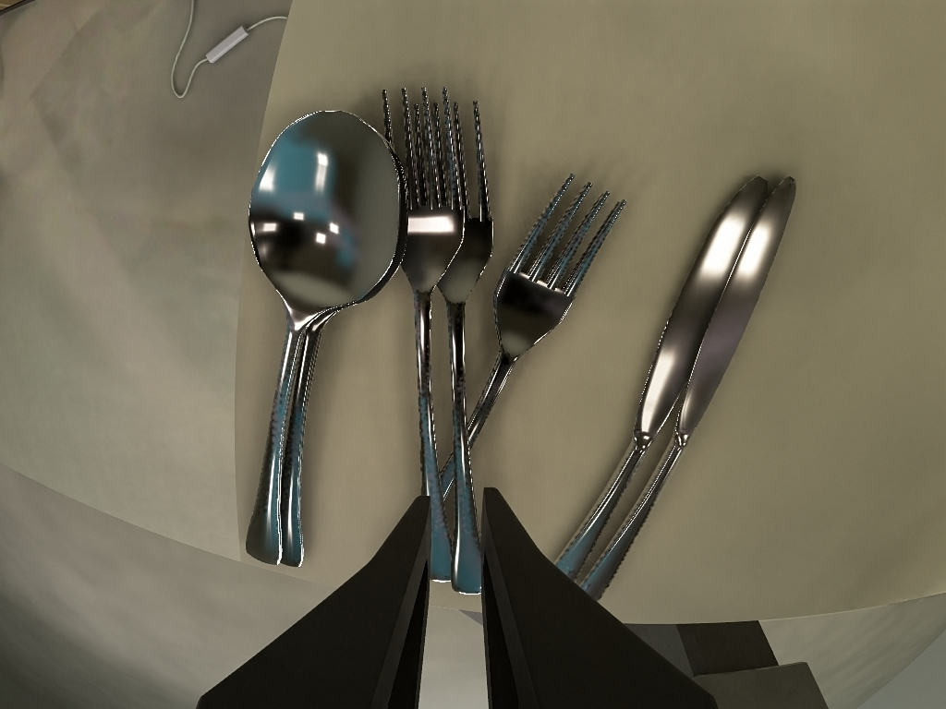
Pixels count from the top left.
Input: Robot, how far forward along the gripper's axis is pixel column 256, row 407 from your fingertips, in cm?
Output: 6.7cm.
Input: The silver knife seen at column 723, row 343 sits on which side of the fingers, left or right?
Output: Right.
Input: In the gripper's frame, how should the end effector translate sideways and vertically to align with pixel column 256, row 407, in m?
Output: Left by 0.081m; down by 0.014m.
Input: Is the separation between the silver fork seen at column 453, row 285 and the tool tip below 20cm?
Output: Yep.
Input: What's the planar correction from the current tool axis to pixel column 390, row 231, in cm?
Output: Left by 1.8cm; up by 5.7cm.
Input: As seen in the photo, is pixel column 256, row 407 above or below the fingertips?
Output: Above.
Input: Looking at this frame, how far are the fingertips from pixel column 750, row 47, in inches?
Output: 6.7in.
